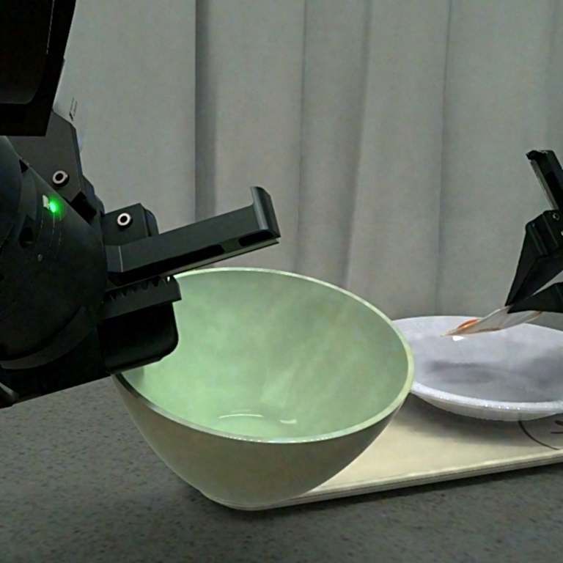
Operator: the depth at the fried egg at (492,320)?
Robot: 62.0 cm
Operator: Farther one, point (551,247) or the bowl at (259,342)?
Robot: Point (551,247)
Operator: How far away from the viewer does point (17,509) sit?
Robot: 46.0 cm
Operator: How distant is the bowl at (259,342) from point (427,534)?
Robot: 15.5 cm
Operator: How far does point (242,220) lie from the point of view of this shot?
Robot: 26.6 cm
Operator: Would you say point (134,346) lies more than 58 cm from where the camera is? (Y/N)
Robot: N
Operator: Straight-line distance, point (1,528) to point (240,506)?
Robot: 13.5 cm
